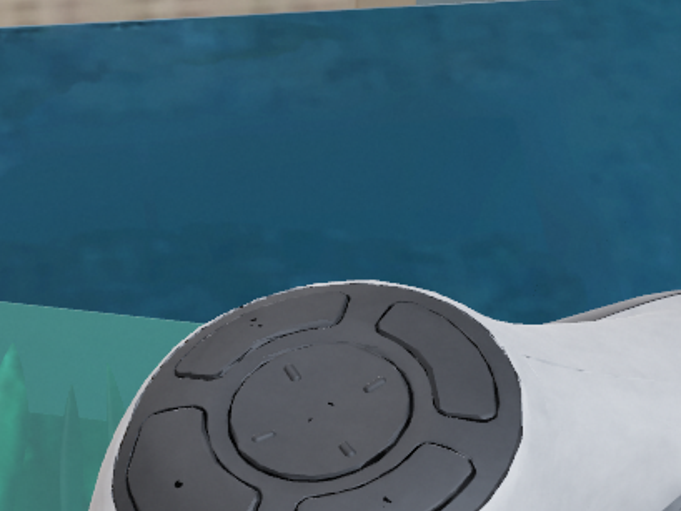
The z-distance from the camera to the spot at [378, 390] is 63.3 centimetres.
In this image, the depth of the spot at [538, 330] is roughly 66.9 centimetres.
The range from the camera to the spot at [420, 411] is 62.8 centimetres.
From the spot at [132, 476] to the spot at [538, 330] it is 8.3 centimetres.
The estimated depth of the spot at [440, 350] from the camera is 63.8 centimetres.
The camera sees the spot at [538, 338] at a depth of 66.1 centimetres.
